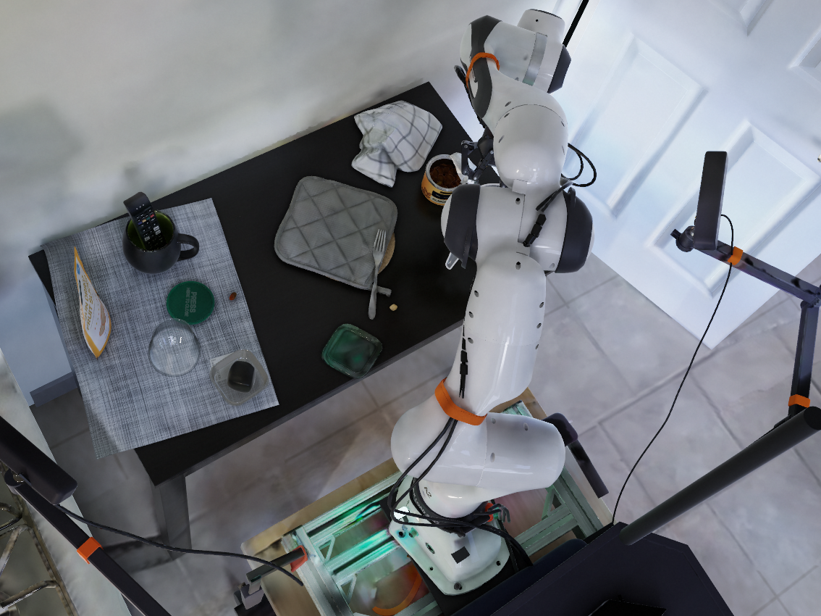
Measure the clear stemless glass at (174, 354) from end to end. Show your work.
Real span ≈ 10.5 cm
Endpoints: (174, 318), (174, 376)
Apparent span = 376 − 318 = 58 px
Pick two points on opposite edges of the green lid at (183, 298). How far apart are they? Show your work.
Real span ≈ 8.8 cm
Endpoints: (168, 292), (212, 311)
Apparent span = √((212 − 168)² + (311 − 292)²) = 48 px
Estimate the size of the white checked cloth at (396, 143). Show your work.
Real span ≈ 16.3 cm
Endpoints: (356, 123), (426, 158)
Apparent span = √((426 − 356)² + (158 − 123)²) = 78 px
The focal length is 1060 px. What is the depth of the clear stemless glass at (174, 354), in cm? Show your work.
Depth = focal length × real span ÷ apparent span = 1060 × 10.5 ÷ 58 = 191.9 cm
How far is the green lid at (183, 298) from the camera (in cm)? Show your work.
Depth = focal length × real span ÷ apparent span = 1060 × 8.8 ÷ 48 = 194.3 cm
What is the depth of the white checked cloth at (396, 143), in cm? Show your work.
Depth = focal length × real span ÷ apparent span = 1060 × 16.3 ÷ 78 = 221.5 cm
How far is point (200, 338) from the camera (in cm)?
193.2
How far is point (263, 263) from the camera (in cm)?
202.2
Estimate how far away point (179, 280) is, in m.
1.975
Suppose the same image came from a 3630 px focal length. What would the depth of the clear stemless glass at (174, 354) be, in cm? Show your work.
Depth = focal length × real span ÷ apparent span = 3630 × 10.5 ÷ 58 = 657.2 cm
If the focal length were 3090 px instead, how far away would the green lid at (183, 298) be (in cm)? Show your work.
Depth = focal length × real span ÷ apparent span = 3090 × 8.8 ÷ 48 = 566.5 cm
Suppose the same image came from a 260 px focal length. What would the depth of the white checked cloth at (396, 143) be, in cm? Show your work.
Depth = focal length × real span ÷ apparent span = 260 × 16.3 ÷ 78 = 54.3 cm
